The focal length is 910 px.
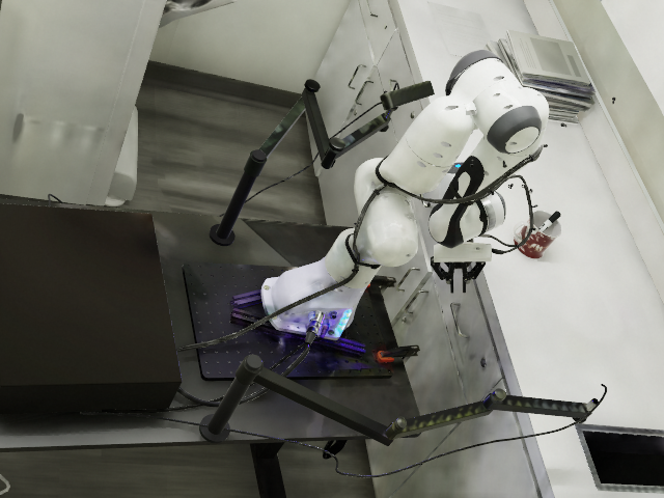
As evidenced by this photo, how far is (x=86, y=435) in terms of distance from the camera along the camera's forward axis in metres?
1.737

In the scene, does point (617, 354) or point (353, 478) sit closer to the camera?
point (617, 354)

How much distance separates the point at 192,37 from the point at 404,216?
1.947m

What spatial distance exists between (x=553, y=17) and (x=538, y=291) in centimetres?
128.4

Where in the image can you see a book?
[552,51]

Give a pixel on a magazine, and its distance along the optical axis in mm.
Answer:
(582,91), 2844 mm

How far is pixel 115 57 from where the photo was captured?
8.386 ft

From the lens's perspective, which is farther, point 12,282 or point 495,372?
point 495,372

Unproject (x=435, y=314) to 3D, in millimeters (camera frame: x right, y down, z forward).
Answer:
(281, 179, 2484)

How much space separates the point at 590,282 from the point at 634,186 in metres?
0.416

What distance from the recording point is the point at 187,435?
181.6cm

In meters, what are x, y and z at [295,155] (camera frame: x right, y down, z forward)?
(-0.147, -0.376, 3.666)

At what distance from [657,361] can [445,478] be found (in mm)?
620

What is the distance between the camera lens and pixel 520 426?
2067mm

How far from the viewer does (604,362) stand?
2.243 metres

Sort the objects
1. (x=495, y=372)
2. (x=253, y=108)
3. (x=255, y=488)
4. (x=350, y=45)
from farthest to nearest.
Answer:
(x=253, y=108) → (x=350, y=45) → (x=255, y=488) → (x=495, y=372)

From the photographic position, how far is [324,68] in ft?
11.719

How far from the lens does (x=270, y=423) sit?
75.01 inches

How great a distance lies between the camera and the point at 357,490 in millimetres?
2762
